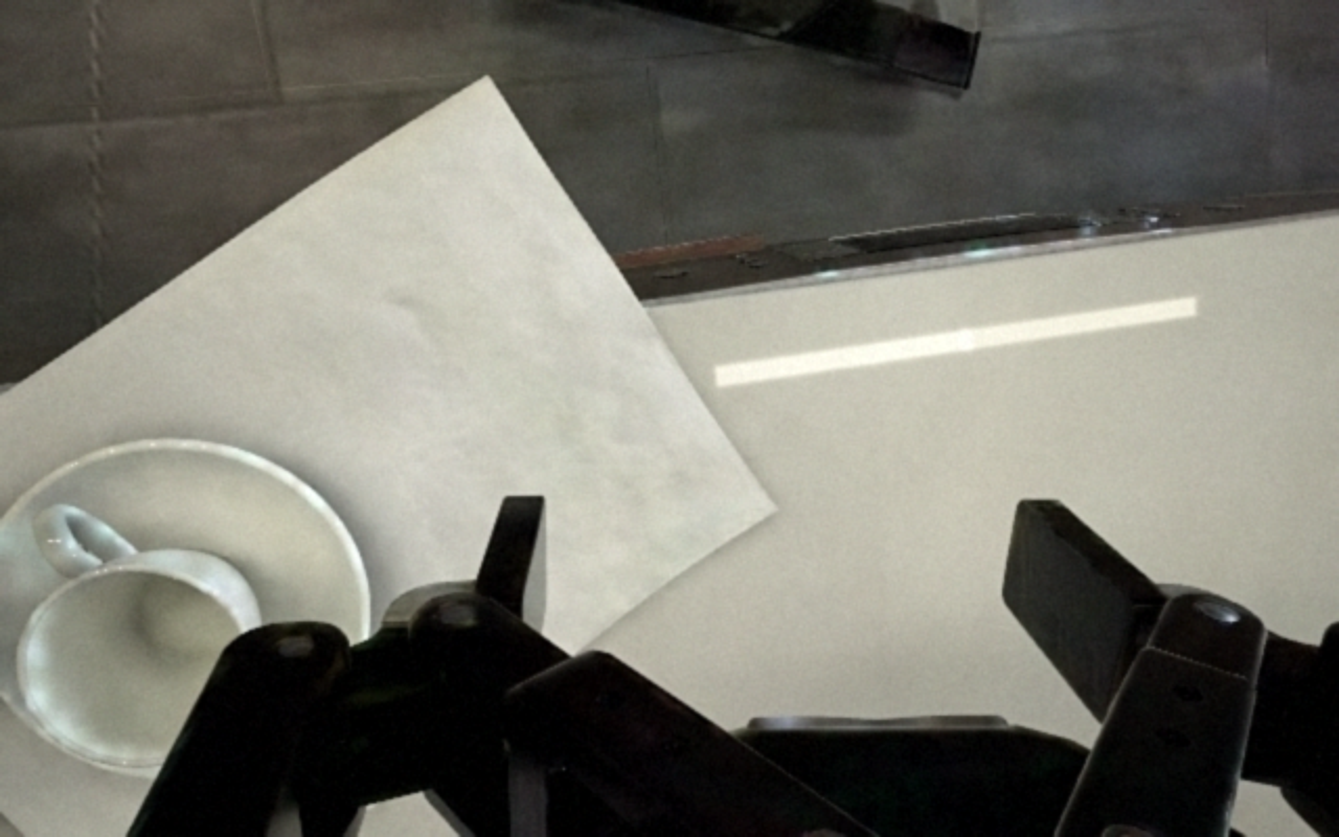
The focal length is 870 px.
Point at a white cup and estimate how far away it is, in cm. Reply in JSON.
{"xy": [149, 624], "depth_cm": 29.3}
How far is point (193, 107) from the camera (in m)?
1.039
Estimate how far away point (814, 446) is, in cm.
33.9
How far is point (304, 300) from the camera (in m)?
0.293
